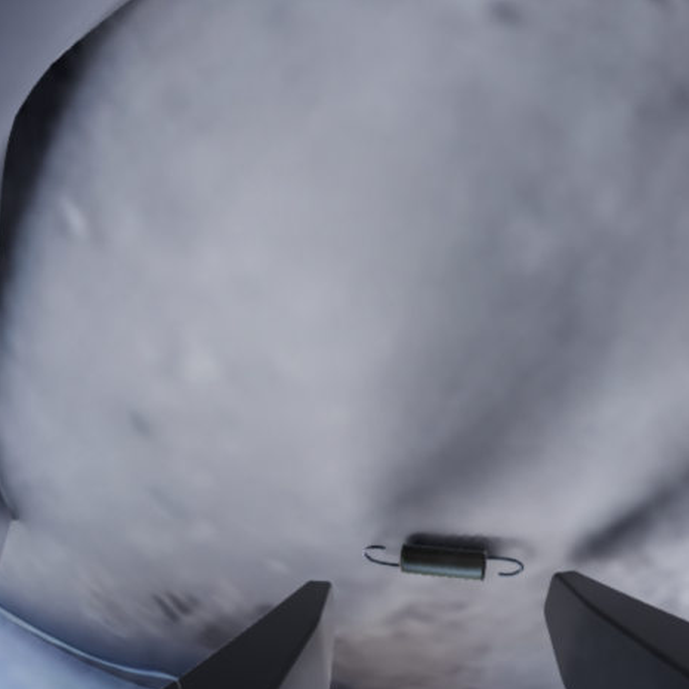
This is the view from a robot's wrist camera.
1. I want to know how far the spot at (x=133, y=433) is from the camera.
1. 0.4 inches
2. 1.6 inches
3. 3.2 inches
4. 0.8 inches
3
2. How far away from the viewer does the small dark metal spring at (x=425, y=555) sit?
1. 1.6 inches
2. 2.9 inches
2
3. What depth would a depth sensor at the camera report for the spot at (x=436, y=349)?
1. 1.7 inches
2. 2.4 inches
2
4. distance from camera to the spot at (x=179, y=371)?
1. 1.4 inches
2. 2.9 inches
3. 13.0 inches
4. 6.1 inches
2
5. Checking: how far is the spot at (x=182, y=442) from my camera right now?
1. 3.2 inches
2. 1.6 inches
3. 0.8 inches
1
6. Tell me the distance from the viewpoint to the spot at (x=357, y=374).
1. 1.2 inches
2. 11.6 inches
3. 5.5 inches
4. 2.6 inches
4
